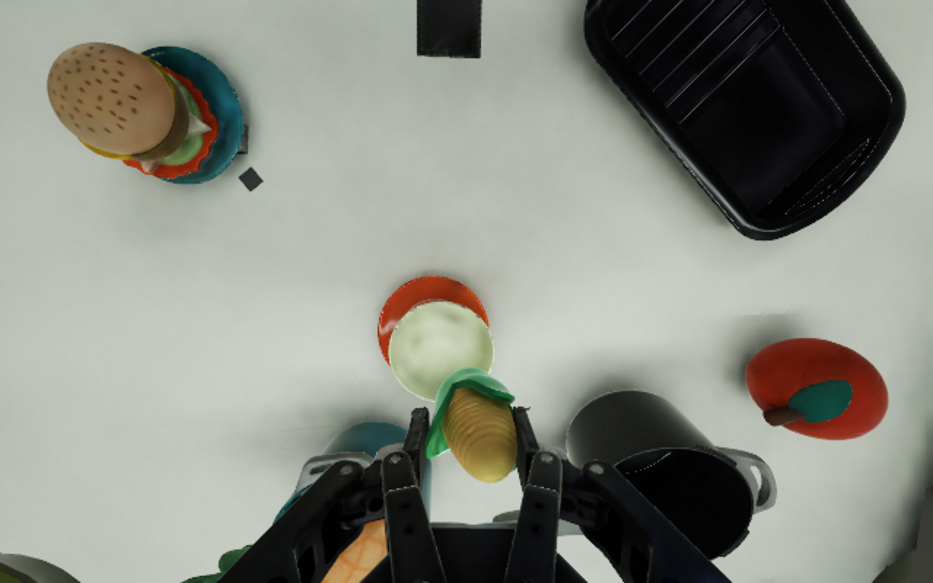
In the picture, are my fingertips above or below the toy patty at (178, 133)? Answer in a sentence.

In the picture, the fingertips are below the toy patty at (178, 133).

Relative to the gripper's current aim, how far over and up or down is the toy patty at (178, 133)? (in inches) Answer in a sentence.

The sideways and vertical offset from the gripper's axis to the toy patty at (178, 133) is 8.0 inches left and 6.9 inches up.

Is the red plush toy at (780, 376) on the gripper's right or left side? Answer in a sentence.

Relative to the end effector, the red plush toy at (780, 376) falls on the right.

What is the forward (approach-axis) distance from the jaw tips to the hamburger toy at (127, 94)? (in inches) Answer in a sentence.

Counting only the direction the gripper points, the hamburger toy at (127, 94) is ahead of the jaw tips by 1.7 inches.

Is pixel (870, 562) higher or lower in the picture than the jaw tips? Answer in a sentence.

In the picture, pixel (870, 562) appears lower than the jaw tips.

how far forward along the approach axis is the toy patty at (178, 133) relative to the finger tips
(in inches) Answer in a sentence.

The remaining forward travel before the fingers are even with the toy patty at (178, 133) is 2.8 inches.

